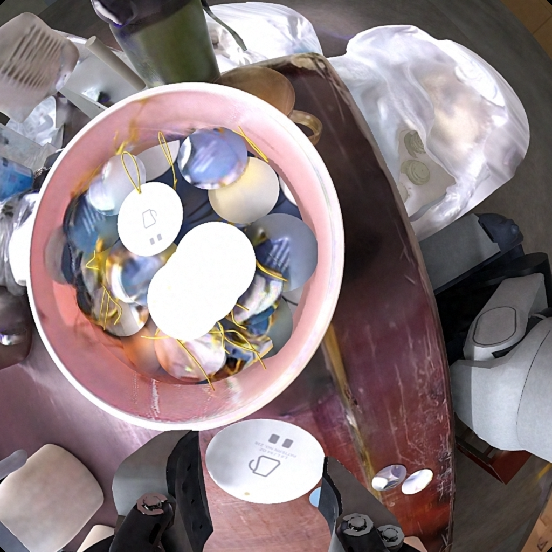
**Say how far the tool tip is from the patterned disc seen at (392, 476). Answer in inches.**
12.1

